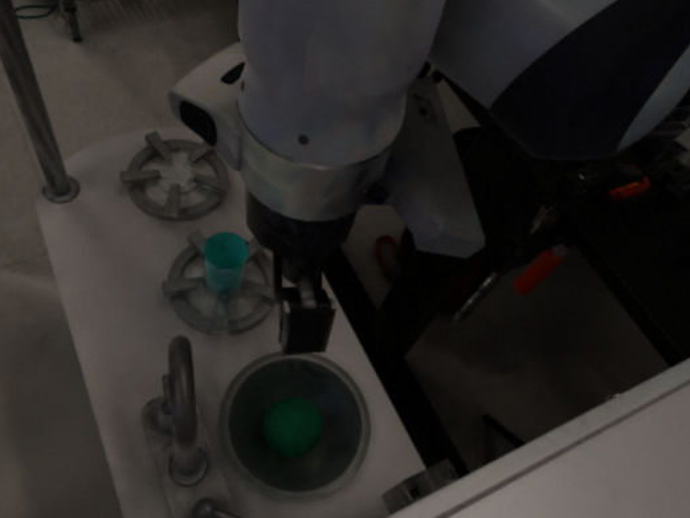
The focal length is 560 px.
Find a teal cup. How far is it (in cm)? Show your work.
Location: (223, 251)
Opposite edges: (215, 292), (230, 233)
Size in pixels = √((230 − 215)² + (292 − 233)²) = 61 px
Physical size ≈ 7.2 cm
Distance from the camera = focal length × physical size ÷ size in pixels = 560 × 7.2 ÷ 61 = 66.1 cm
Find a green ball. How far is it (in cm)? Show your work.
Location: (295, 423)
Opposite edges: (293, 397), (293, 458)
Size in pixels = 458 − 397 = 61 px
Physical size ≈ 6.5 cm
Distance from the camera = focal length × physical size ÷ size in pixels = 560 × 6.5 ÷ 61 = 59.7 cm
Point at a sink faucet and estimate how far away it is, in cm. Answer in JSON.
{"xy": [183, 363], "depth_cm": 44.6}
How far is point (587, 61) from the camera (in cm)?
22.1
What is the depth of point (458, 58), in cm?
26.4
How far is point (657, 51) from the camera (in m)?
0.214
